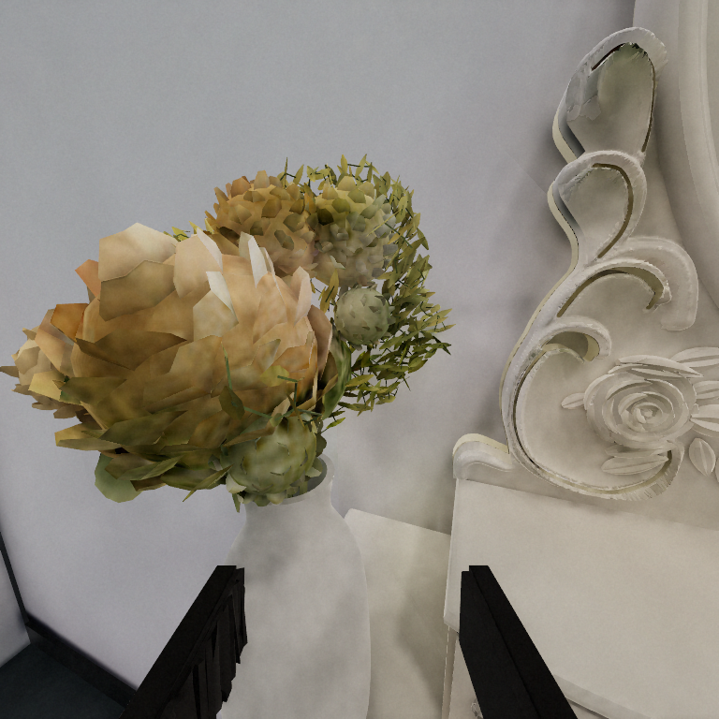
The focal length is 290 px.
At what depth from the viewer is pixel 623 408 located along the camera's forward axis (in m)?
0.205

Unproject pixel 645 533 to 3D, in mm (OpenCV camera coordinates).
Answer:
(213, 129, 218)

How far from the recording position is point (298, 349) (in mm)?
77

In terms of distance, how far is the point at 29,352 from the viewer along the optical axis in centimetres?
7.9

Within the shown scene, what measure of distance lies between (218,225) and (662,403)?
0.922ft

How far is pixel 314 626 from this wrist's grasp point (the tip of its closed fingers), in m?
0.054

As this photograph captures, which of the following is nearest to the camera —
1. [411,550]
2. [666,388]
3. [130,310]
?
[130,310]

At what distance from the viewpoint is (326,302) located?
0.127m

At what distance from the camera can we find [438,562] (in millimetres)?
300

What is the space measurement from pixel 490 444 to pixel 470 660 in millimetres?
214

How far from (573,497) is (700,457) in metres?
0.088

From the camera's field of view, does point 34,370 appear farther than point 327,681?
No

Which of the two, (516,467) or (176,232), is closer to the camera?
(176,232)

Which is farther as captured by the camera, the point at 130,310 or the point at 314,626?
the point at 314,626

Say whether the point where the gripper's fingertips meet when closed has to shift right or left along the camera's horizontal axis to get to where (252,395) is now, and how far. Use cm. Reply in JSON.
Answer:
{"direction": "left", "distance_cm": 2.5}

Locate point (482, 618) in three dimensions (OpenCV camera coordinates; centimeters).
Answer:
(3.4, 7.2, 8.2)

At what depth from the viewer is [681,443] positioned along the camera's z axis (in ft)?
0.708

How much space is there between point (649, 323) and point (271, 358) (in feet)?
0.873

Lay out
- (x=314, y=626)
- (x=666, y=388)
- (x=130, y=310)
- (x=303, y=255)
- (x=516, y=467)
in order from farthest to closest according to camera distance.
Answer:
(x=516, y=467)
(x=666, y=388)
(x=314, y=626)
(x=303, y=255)
(x=130, y=310)

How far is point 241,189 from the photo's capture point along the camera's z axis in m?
0.103

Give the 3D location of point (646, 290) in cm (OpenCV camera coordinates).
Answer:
(19.5, -4.7, 19.9)

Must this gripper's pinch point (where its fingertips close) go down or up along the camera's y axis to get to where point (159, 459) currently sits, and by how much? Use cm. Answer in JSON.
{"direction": "up", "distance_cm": 5.8}

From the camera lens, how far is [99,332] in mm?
67

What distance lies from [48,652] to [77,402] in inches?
54.54

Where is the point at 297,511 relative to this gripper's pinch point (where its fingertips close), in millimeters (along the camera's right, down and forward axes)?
(-26, -14, 35)

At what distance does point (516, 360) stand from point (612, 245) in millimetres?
100

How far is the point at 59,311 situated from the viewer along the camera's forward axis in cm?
6.8
